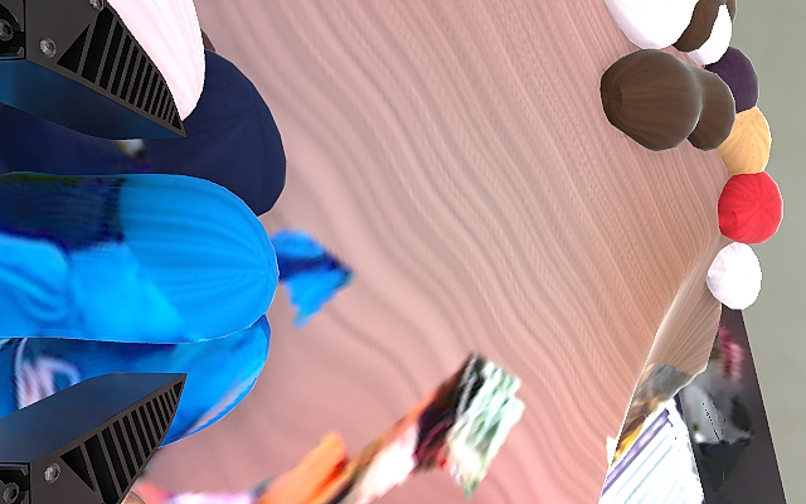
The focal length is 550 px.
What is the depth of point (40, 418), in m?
0.13
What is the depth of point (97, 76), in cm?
12.4
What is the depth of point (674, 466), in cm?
83.4
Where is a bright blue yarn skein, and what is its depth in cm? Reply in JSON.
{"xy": [78, 248], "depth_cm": 17.6}
